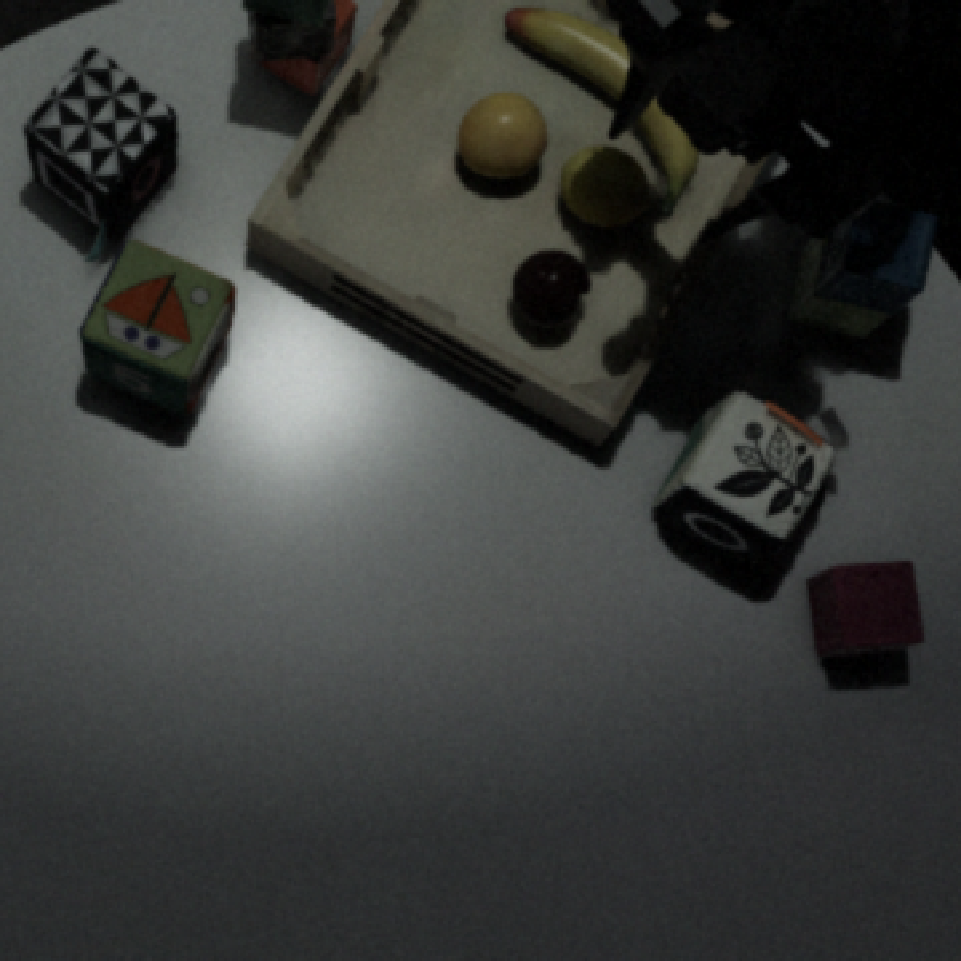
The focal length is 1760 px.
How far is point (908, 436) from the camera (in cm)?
120.0
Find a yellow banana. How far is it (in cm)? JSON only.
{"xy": [607, 68], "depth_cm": 121.4}
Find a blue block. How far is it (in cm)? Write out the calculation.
Location: (887, 260)
Edge pixels: (864, 306), (891, 204)
Span in pixels = √((891 - 864)² + (306 - 204)²) = 106 px
Real span ≈ 6.9 cm
Distance = focal length · real span / span in pixels = 1760 · 6.9 / 106 = 114.6 cm
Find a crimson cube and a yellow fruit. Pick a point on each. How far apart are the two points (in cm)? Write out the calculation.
Crimson cube: at (860, 609), depth ≈ 111.9 cm
Yellow fruit: at (588, 174), depth ≈ 117.8 cm
Difference across the image ≈ 33.0 cm
Depth difference = 117.8 - 111.9 = 5.9 cm
Distance = √(difference across the image² + depth difference²) = √(33.0² + 5.9²) = 33.5 cm
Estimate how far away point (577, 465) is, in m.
1.188
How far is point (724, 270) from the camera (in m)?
1.222
